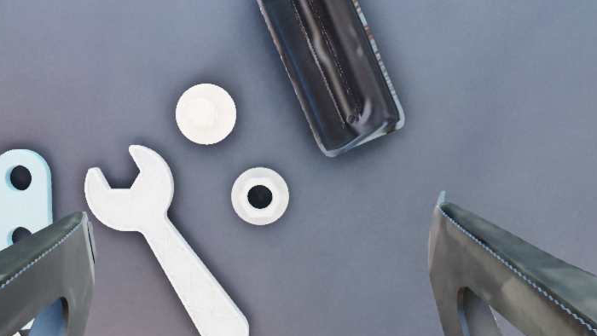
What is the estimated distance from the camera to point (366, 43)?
11.61 inches

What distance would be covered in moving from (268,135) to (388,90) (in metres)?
0.07

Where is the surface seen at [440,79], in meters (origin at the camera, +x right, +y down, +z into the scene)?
(0.080, -0.050, 0.315)

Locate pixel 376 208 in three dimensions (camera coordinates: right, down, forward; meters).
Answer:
(0.044, 0.023, 0.317)

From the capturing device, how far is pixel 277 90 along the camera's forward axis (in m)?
0.31

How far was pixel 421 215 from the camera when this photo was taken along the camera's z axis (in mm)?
318

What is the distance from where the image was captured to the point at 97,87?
306mm

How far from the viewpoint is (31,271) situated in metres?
0.08

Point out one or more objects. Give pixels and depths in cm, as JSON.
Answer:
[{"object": "black case", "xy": [326, 67], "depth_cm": 30.9}, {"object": "white plastic bolt", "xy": [211, 105], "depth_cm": 27.4}, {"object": "white plastic wrench", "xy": [223, 327], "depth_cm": 30.9}, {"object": "light blue plastic strip", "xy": [14, 211], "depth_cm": 29.9}, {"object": "white plastic nut", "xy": [244, 211], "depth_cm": 31.0}]

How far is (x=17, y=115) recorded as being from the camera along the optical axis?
11.99 inches

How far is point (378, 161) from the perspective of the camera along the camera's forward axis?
316 millimetres

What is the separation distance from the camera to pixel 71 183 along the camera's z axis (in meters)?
0.31

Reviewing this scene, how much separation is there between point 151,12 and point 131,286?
0.16m

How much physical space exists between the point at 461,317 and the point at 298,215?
0.21 metres

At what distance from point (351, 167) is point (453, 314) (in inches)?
8.32
